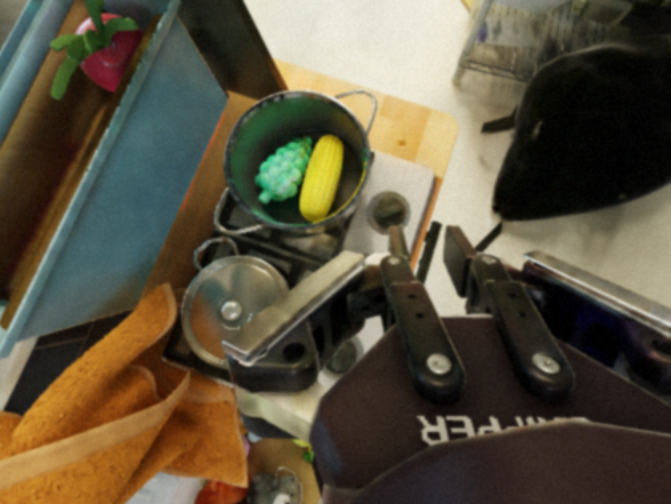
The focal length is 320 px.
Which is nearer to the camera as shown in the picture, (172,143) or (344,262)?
(344,262)

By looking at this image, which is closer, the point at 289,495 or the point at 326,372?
the point at 326,372

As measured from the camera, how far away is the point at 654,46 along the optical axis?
2.390 feet

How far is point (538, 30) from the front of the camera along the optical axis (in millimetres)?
821

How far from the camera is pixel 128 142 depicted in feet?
0.811

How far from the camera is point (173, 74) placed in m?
0.260

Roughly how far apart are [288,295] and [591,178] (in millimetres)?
942

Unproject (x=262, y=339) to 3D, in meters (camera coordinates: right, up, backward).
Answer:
(-0.018, -0.022, -0.087)

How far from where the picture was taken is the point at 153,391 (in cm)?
31.3

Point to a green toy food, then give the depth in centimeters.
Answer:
[281,184], 30.9 centimeters

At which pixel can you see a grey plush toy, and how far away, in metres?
(261, 490), 0.418 metres

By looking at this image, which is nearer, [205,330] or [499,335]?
[499,335]

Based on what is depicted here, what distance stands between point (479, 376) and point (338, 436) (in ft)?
0.119

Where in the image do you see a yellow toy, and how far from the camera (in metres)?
(316, 191), 0.307 metres

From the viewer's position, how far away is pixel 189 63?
0.271m

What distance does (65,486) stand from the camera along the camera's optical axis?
233 millimetres

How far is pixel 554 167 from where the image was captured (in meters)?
0.735

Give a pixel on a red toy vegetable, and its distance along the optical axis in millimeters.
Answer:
(113, 42), 235 millimeters

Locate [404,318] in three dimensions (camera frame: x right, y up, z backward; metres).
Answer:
(0.020, -0.018, -0.089)

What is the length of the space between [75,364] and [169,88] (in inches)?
8.50

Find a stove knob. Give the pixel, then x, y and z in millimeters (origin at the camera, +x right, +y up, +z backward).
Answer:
(394, 215), at (67, 40, -336)

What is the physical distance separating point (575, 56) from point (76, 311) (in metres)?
1.147
